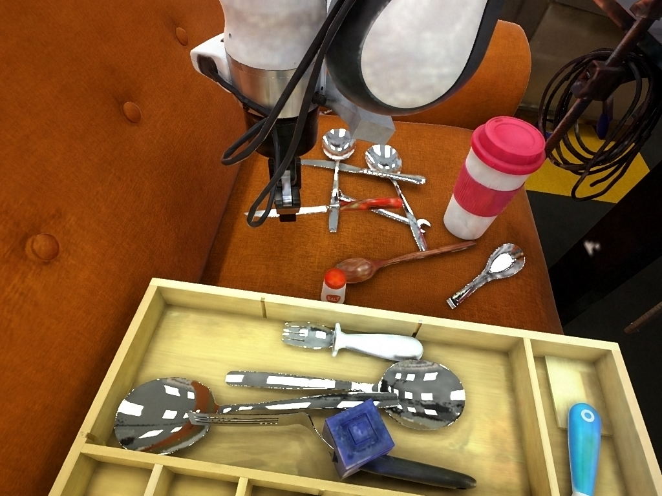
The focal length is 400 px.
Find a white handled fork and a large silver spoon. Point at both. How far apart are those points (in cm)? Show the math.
White handled fork: pixel (395, 345), depth ~ 38.1 cm
Large silver spoon: pixel (420, 390), depth ~ 36.8 cm
Difference in the image plane ~ 4.3 cm
Depth difference = 38.1 - 36.8 = 1.3 cm
Distance = sqrt(difference in the image plane**2 + depth difference**2) = sqrt(4.3**2 + 1.3**2) = 4.5 cm
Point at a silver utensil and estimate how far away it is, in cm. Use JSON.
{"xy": [152, 431], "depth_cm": 33.2}
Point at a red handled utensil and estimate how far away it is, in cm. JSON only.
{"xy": [384, 201], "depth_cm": 53.6}
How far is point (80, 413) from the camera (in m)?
0.347
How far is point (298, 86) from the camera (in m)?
0.337
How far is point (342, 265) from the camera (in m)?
0.582
